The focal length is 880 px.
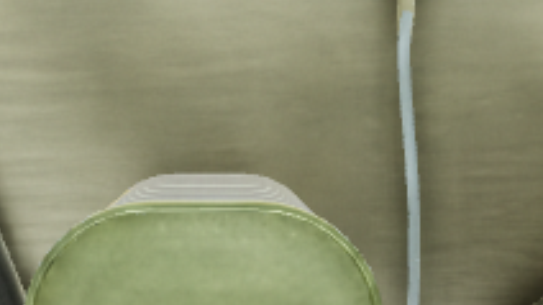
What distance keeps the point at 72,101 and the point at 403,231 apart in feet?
0.335

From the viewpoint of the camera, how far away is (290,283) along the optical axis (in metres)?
0.139

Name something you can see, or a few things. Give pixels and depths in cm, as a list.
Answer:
- tin can [57, 249]: 13.4 cm

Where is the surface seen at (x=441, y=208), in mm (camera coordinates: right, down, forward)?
(49, 16, 257)

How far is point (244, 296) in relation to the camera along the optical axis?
13.9 centimetres

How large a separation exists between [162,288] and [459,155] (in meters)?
0.140

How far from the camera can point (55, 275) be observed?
0.137 metres

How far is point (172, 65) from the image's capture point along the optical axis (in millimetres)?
250

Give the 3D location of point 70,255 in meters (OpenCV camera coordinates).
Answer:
(-0.032, 0.016, 0.137)

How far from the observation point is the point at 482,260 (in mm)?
258

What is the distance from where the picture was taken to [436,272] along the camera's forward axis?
25.8 centimetres

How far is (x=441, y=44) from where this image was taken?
0.254 metres

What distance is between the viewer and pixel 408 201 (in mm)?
249
